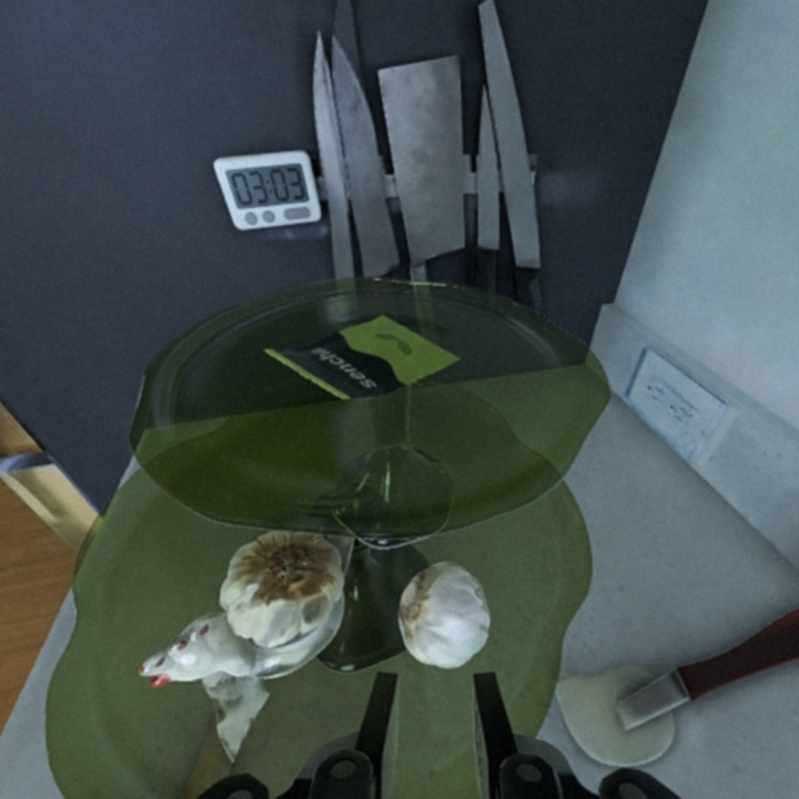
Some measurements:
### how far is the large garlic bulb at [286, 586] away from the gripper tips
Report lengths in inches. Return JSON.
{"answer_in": 3.0}

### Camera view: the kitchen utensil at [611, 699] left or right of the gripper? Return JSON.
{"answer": "right"}

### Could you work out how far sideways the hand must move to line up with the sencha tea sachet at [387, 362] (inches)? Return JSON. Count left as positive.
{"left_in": 0.9}

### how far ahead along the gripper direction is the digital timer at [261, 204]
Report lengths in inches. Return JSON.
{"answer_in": 7.8}

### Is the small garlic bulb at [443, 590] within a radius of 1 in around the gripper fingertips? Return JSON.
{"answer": false}

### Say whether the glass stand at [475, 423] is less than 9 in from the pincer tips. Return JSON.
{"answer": true}

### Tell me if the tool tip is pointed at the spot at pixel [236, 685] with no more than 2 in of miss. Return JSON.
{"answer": false}

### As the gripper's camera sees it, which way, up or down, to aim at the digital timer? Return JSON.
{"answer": "up"}

